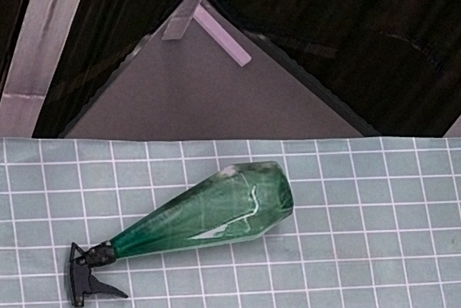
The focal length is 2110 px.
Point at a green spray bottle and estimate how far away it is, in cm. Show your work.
Position in the image: (217, 211)
Opposite edges: (185, 190), (217, 245)
Span in the image = √((217 − 185)² + (245 − 190)²) = 64 px
Real span ≈ 8.1 cm
Distance from the camera = focal length × real span ÷ span in the image = 2110 × 8.1 ÷ 64 = 267.0 cm
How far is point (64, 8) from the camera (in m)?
2.79
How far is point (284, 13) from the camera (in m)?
3.46
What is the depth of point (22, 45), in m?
2.88
